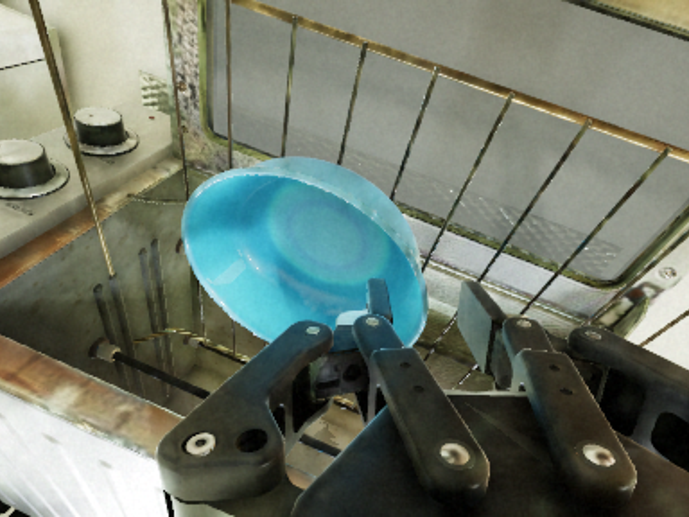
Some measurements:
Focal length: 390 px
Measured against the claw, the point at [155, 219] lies left.
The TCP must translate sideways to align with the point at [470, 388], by 8.0 centimeters right.
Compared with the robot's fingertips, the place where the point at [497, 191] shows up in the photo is higher.
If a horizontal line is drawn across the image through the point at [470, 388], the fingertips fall above it.
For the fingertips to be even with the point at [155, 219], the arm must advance 12.9 centimeters.
